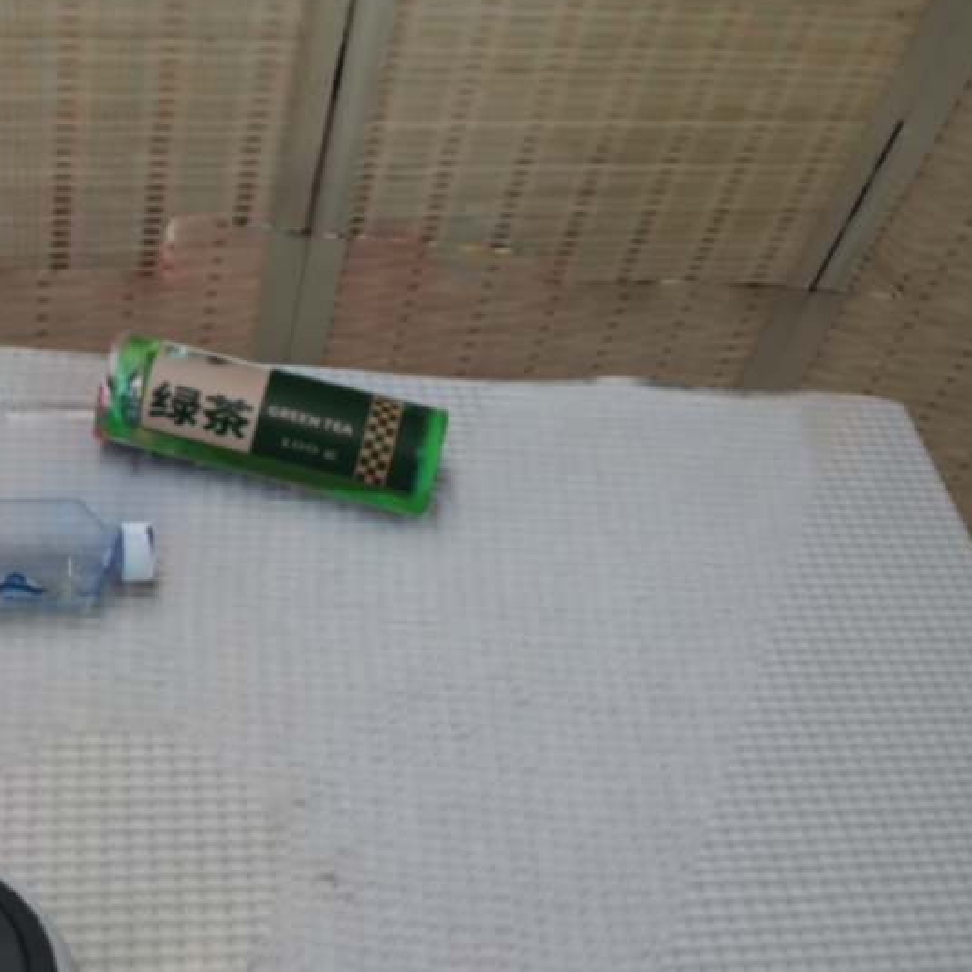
What does the green can at <337, 463> measure lengthwise in mm? Leave out the unit.
Answer: 190
Give me the range from the camera to the green can at <337, 463>. In mm, please. Leave out the unit.
Answer: 817
I'm wondering whether the green can at <337, 463> is less wide than 100 millimeters.
Answer: yes
